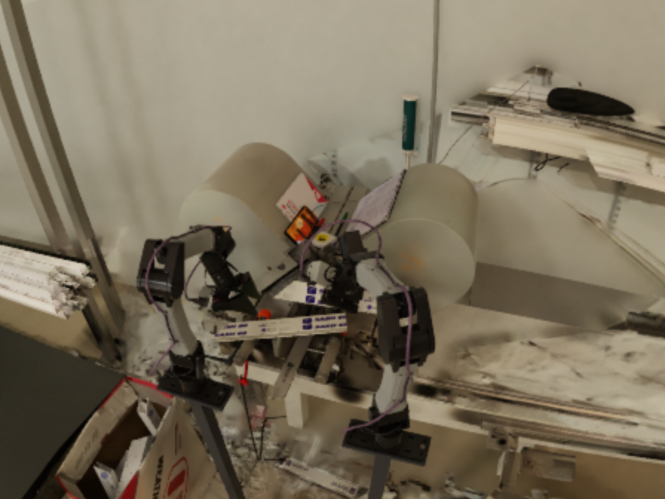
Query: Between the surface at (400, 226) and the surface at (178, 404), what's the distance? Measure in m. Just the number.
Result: 1.07
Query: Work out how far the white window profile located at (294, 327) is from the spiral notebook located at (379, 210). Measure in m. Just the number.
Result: 0.42
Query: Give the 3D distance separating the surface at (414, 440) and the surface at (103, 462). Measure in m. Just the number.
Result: 1.32
